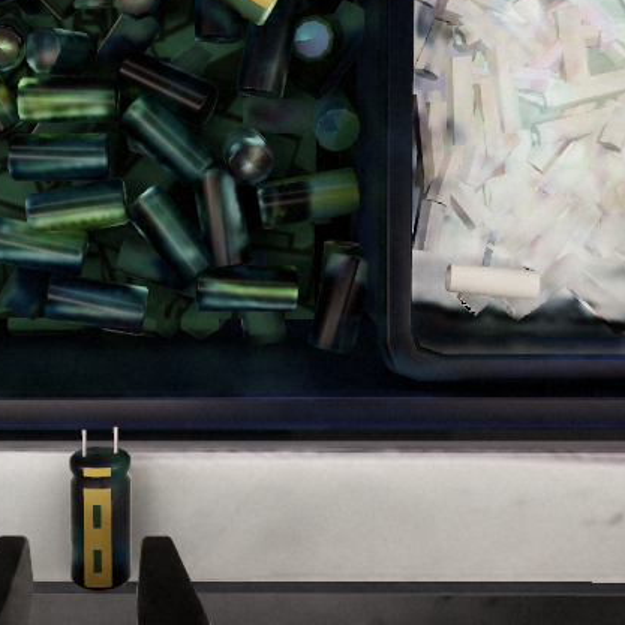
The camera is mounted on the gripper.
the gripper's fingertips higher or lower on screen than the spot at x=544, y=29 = lower
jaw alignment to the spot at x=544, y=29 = 7.5 cm right, then 6.5 cm up
